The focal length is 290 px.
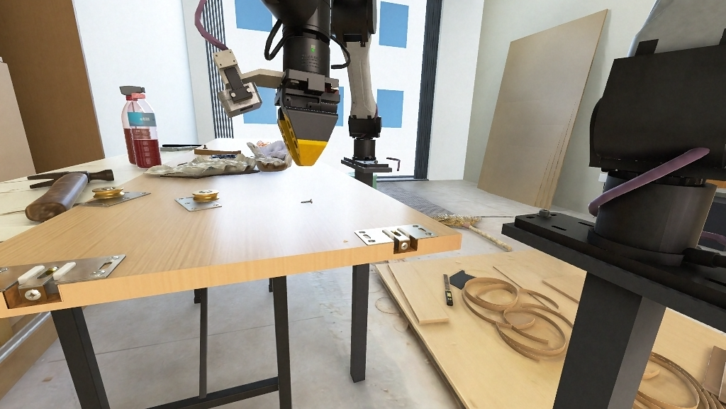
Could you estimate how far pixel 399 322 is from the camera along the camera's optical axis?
4.372 feet

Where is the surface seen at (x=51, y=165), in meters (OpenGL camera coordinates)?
(-1.634, 0.203, -1.521)

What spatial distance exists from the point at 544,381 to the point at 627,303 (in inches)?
38.62

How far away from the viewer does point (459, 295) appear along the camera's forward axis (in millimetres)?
1472

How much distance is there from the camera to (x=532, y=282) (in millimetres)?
1618

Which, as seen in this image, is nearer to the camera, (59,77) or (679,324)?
(679,324)

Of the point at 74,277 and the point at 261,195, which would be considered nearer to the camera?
the point at 74,277

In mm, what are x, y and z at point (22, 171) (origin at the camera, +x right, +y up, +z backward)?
(-1368, 132, -1165)

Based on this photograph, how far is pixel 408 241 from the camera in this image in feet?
0.886

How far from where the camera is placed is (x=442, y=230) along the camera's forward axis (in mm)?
300

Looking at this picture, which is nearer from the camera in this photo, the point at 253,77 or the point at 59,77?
the point at 253,77

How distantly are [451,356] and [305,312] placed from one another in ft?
2.229

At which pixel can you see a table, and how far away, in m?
[257, 386], 0.676 m

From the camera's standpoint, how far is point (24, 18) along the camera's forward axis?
4.446 feet

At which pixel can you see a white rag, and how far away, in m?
(201, 167), 0.551 m

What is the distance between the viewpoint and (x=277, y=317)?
2.030 feet

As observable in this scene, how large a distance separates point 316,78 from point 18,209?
440 millimetres

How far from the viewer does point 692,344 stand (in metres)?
1.169

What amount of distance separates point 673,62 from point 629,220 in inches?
4.36

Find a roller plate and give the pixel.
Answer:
[113,196]
